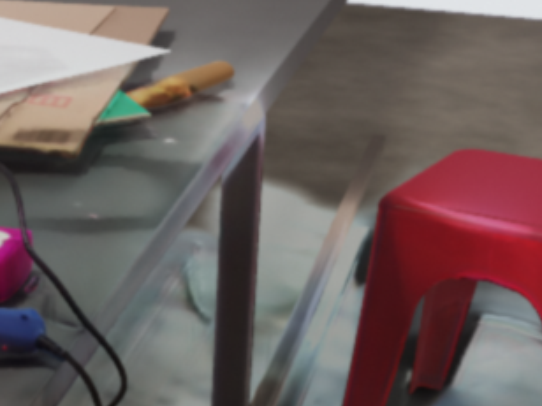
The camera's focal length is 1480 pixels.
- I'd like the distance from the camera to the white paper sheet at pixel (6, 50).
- 1.43 m
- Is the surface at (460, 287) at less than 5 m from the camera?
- yes
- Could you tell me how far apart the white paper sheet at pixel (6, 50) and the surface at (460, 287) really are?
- 1.10 m
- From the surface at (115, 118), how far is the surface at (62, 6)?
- 0.39 m
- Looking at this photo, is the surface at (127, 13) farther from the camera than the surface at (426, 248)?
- no
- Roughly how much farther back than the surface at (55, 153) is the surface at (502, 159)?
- 0.99 m
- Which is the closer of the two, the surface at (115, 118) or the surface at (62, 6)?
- the surface at (115, 118)
